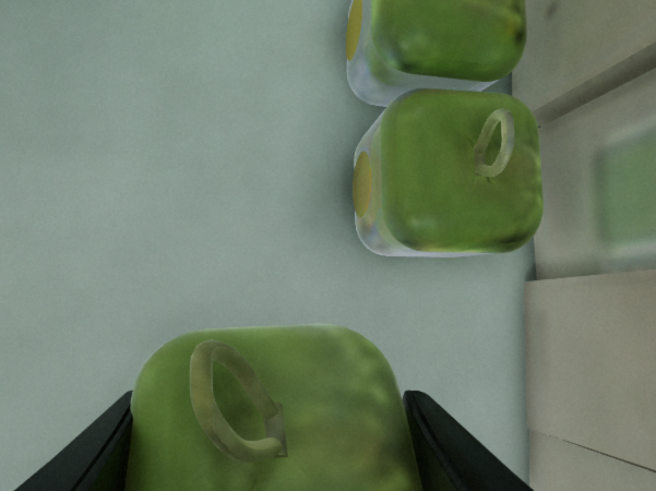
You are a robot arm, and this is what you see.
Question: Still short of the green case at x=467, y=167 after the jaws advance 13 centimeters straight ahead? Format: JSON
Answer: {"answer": false}

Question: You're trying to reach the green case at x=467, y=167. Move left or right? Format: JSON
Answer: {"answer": "right"}

